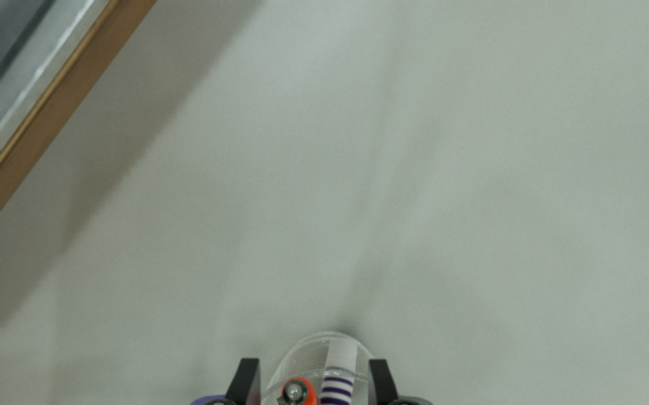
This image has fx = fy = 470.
real distance pixel (348, 28) to pixel (378, 306): 6 in.
real distance pixel (59, 303) to pixel (598, 285): 13 in.
real distance pixel (601, 146) to pixel (434, 61): 4 in.
